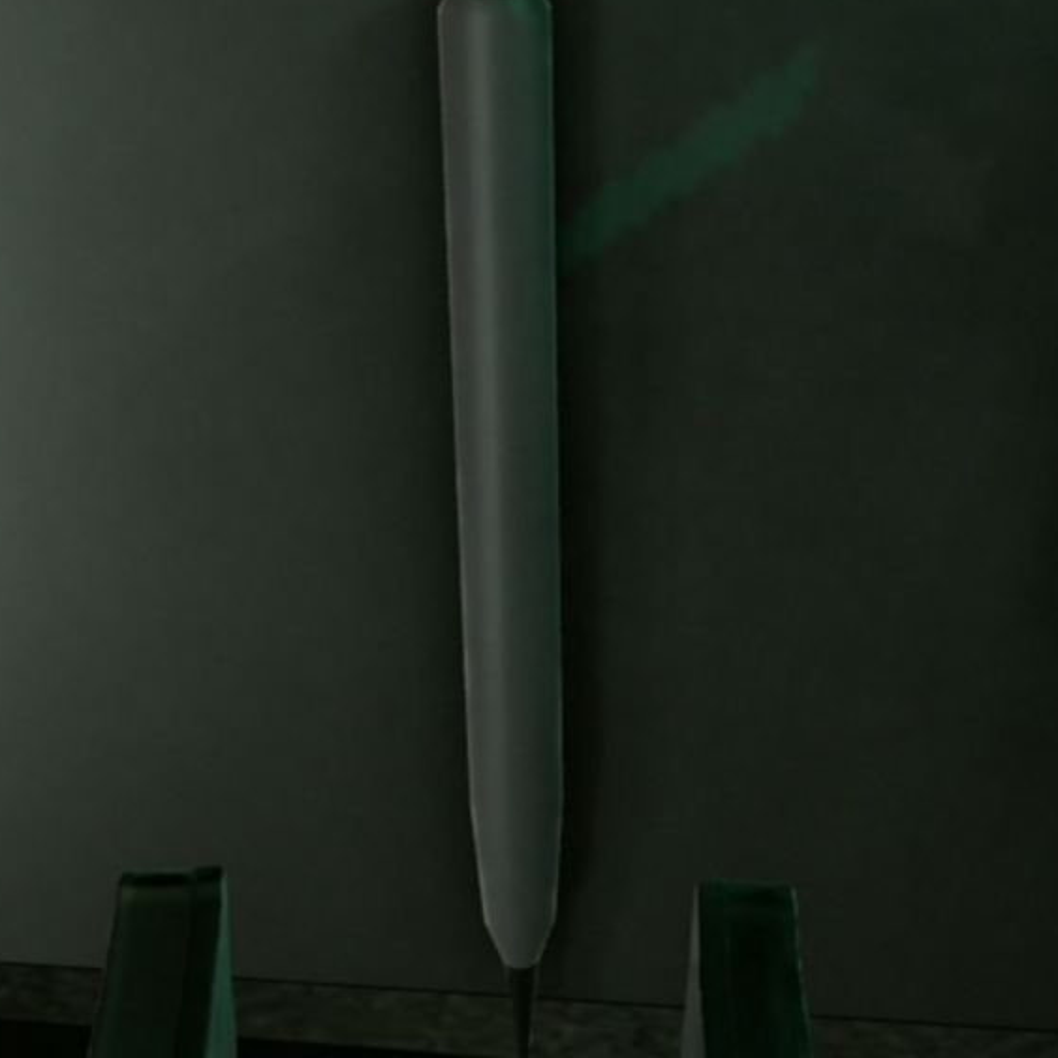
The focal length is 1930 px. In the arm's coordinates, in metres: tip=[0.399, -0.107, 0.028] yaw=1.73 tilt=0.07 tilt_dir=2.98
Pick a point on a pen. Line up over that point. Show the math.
Pen: at (512, 863)
Spot straight below the gripper: (473, 588)
Gap right in the image ~ 0.003 m
Gap up in the image ~ -0.031 m
Image right, in the arm's axes = (cos(yaw), sin(yaw)) = (cos(1.73), sin(1.73)) = (-0.159, 0.987)
Image up, in the arm's axes = (-sin(yaw), cos(yaw)) = (-0.987, -0.159)
Move = gap right * image right + gap up * image up = 0.003 * (-0.159, 0.987) + (-0.031) * (-0.987, -0.159) = (0.030, 0.008) m
Goal = tip + move = (0.399, -0.107) + (0.030, 0.008) = (0.429, -0.099) m
Length of the move = sqrt(0.030**2 + 0.008**2) = 0.031 m
Lined up already (within 0.02 m)? 0.031 >= 0.02, so no
